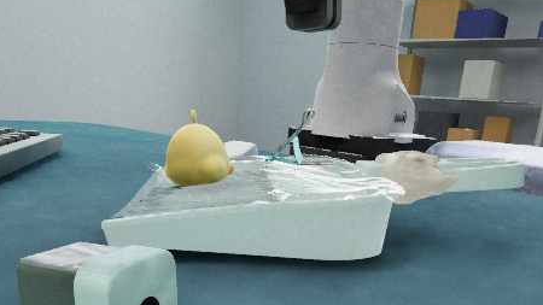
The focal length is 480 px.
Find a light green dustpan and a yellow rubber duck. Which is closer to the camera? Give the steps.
Light green dustpan: pixel (284, 211), depth ≈ 18.9 cm
Yellow rubber duck: pixel (204, 151), depth ≈ 23.8 cm
Depths: 18.9 < 23.8
Closer to the camera: light green dustpan
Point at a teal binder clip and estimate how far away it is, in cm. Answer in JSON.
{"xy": [295, 134], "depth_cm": 28.5}
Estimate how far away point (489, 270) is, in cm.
21.0
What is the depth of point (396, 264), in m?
0.208
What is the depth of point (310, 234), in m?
0.195
